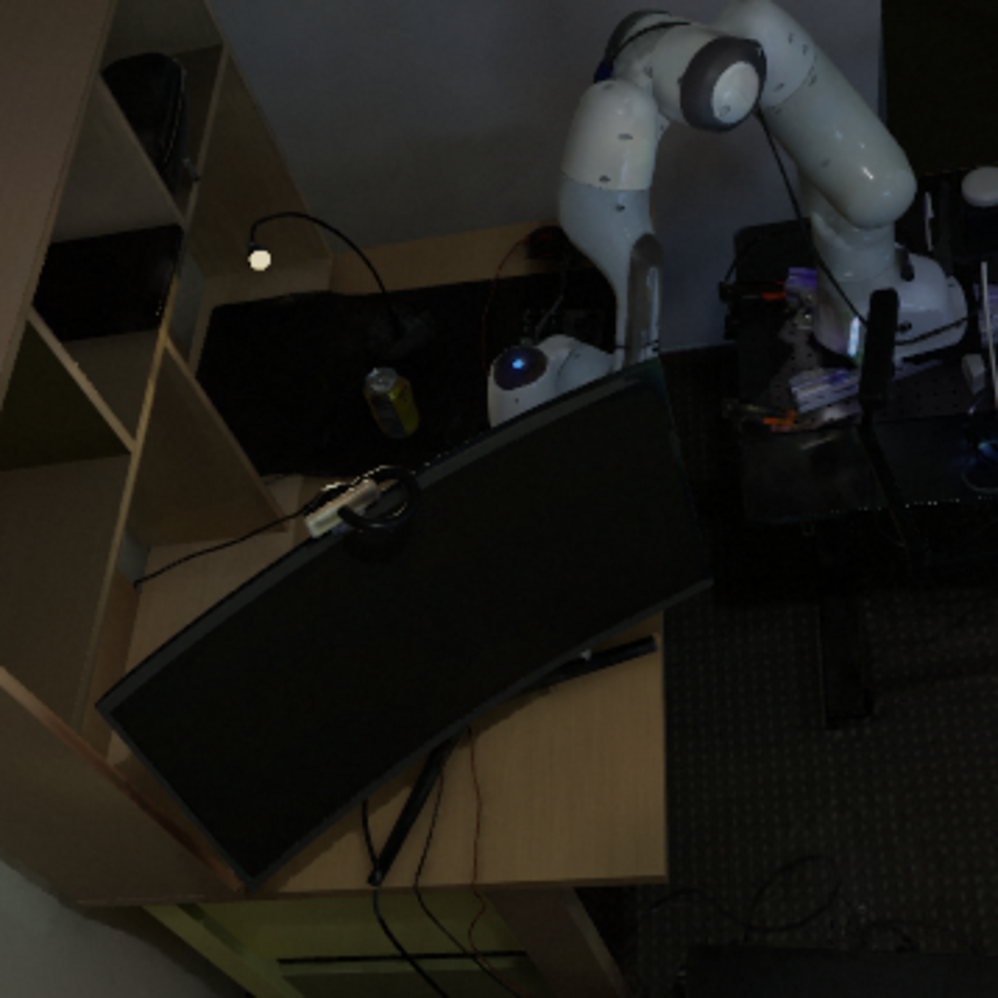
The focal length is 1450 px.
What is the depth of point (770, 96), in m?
1.758
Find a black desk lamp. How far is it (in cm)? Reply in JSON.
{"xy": [397, 330], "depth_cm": 244.2}
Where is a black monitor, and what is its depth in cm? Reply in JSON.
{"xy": [550, 500], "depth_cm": 169.8}
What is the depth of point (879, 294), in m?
1.768
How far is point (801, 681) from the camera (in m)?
2.795
